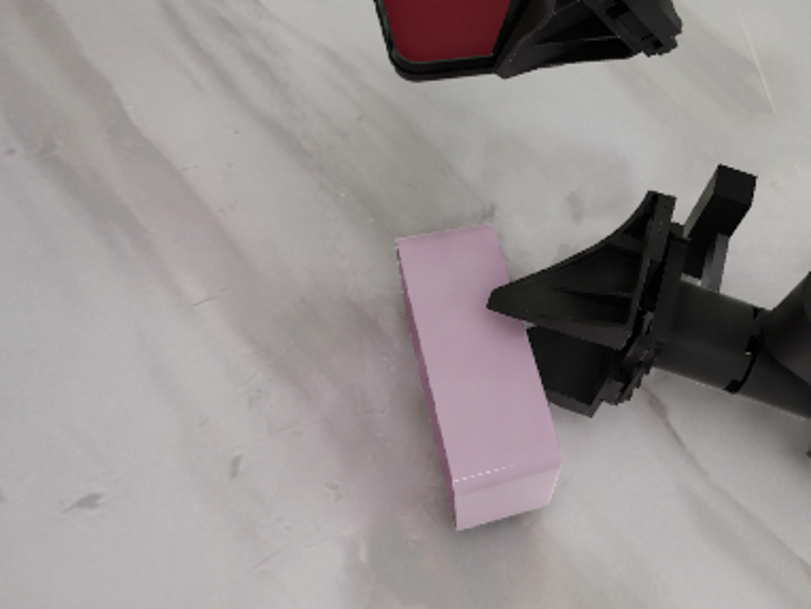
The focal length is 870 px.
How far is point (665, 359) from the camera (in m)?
0.514
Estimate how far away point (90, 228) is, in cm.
66.0
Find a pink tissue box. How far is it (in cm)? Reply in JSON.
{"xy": [502, 423], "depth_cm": 47.0}
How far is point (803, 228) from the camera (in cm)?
65.1
